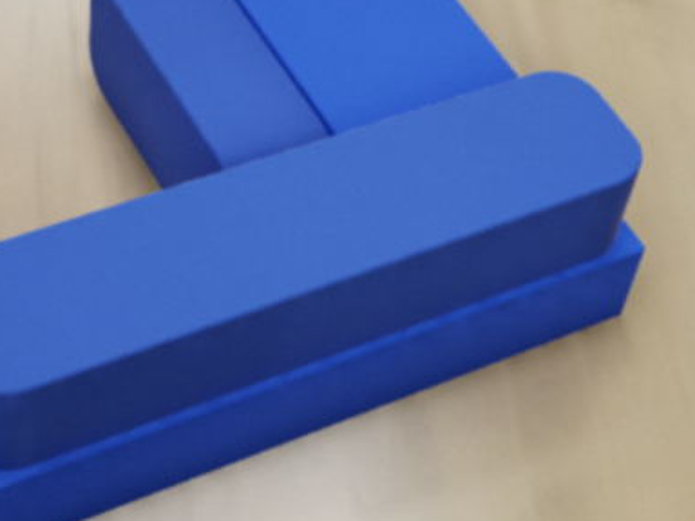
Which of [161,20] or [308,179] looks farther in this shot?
[161,20]

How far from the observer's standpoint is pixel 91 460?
305mm

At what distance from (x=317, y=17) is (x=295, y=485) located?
87 millimetres

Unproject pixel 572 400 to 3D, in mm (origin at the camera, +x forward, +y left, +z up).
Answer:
(346, -40, -25)

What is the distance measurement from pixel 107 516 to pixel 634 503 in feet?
0.293

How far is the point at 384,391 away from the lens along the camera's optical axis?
13.22 inches

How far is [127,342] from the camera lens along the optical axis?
0.293 meters

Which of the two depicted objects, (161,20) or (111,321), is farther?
(161,20)

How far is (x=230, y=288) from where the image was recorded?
302mm

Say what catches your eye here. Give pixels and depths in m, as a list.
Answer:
- blue joined blocks [475, 196]: 0.320 m

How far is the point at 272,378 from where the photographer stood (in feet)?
1.039

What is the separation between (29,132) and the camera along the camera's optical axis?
37.1cm

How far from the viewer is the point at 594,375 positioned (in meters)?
0.350

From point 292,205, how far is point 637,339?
7.9 centimetres

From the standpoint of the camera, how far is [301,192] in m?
0.316

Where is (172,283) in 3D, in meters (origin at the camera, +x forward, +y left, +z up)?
(0.301, 0.027, -0.003)

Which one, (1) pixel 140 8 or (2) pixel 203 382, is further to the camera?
(1) pixel 140 8

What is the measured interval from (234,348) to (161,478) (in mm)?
30
